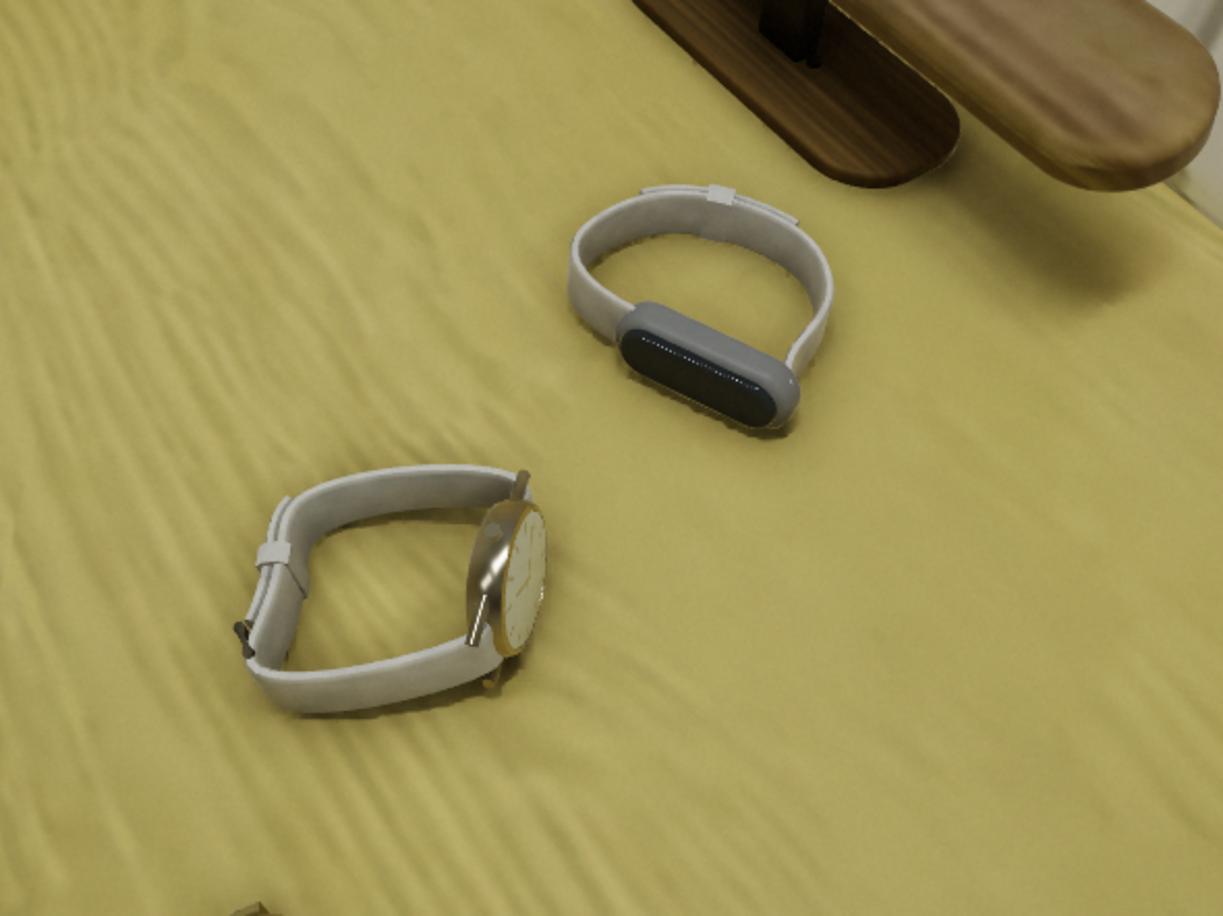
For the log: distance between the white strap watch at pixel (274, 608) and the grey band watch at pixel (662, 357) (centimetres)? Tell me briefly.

10.8 cm

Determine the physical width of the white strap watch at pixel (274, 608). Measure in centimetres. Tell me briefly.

Something like 6.2 cm.

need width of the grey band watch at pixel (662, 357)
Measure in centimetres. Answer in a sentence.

It measures about 7.0 cm.

